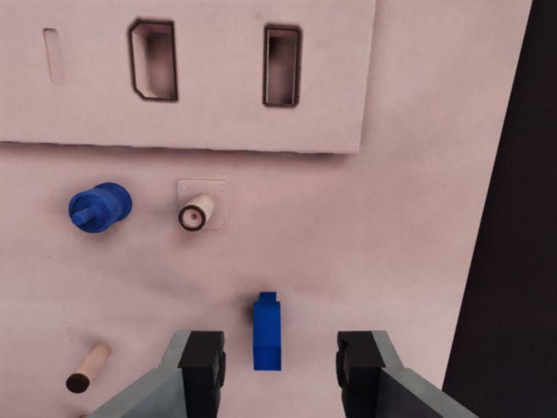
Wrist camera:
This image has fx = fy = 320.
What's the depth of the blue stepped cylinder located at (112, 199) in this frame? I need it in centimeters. 10 centimeters
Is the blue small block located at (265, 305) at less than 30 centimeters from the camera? yep
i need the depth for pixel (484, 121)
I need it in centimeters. 11 centimeters
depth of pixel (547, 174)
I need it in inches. 5 inches
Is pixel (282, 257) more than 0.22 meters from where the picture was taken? nope
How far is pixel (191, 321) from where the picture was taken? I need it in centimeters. 13 centimeters
